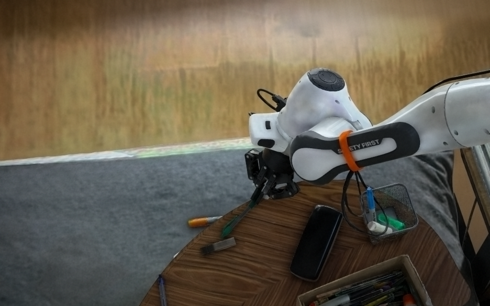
Ignore everything else; how wide is the black glasses case at (x=318, y=254)? Use meters.
~0.07 m

